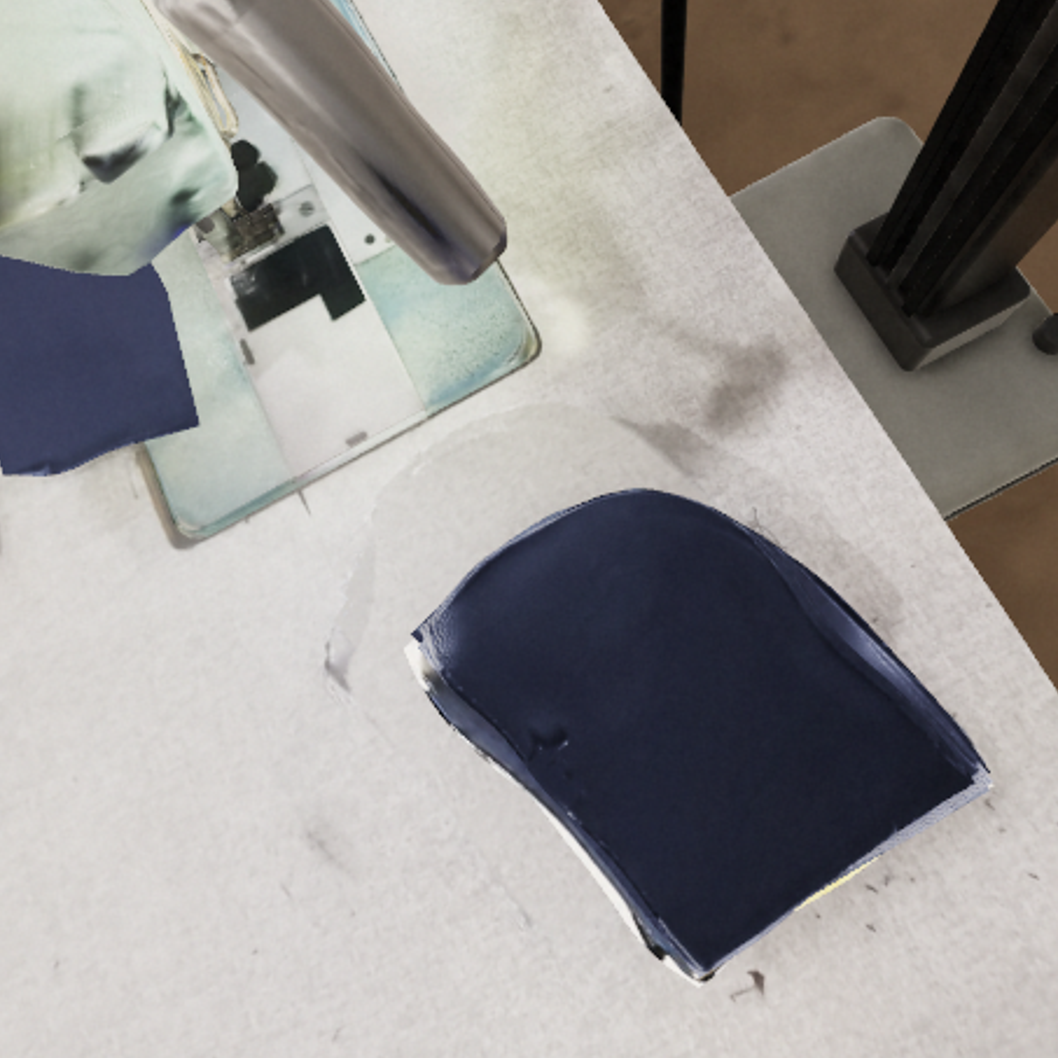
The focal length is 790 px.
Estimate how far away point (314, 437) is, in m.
0.355
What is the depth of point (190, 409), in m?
0.366
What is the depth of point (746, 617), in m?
0.248
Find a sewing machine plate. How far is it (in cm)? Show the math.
Pixel: (342, 391)
Endpoints: (254, 378), (377, 316)
Span in pixels = sqrt((377 - 254)**2 + (378 - 316)**2) = 138 px
Physical span ~ 6.4 cm
Depth = focal length * physical span / span in pixels = 790 * 6.4 / 138 = 36.6 cm
